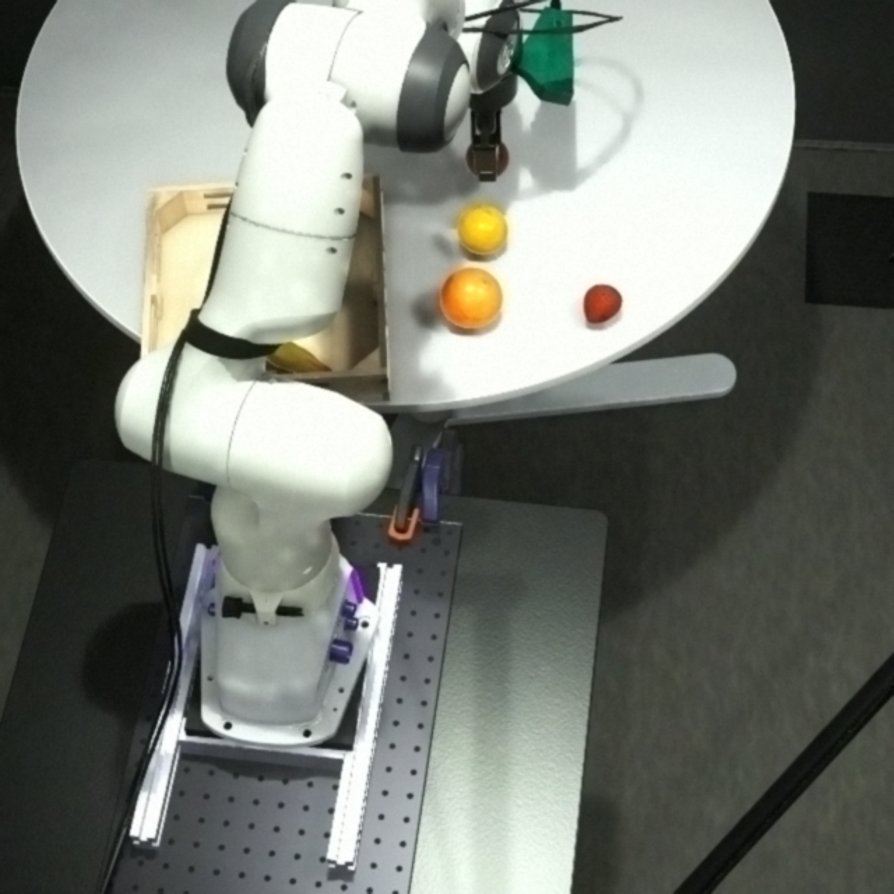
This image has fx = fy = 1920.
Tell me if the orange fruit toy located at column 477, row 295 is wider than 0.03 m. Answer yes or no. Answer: Yes
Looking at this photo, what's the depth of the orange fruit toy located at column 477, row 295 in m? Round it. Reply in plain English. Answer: I'd estimate 2.2 m.
